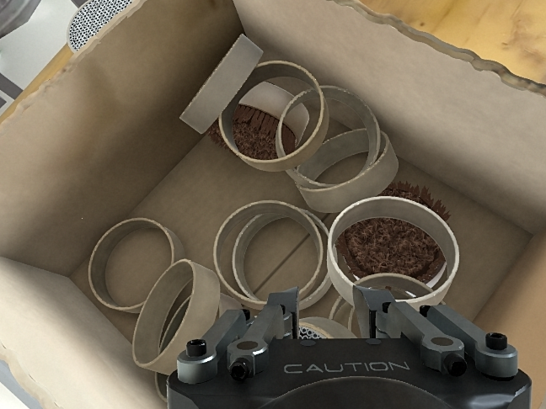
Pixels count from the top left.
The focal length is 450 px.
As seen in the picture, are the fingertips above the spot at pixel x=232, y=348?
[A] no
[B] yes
B
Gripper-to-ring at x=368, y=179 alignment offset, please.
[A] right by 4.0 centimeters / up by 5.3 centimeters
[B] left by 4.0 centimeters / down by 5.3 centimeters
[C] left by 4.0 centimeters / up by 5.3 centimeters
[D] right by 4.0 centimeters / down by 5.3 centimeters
A
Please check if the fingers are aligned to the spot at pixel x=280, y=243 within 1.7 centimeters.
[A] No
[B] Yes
A
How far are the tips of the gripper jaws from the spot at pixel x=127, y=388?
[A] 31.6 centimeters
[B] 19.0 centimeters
B
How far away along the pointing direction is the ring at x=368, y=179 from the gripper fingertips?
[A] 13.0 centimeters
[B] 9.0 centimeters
A
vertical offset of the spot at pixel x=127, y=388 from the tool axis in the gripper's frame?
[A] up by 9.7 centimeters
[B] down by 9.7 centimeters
B
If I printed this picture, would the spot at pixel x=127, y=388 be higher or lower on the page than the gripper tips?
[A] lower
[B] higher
A
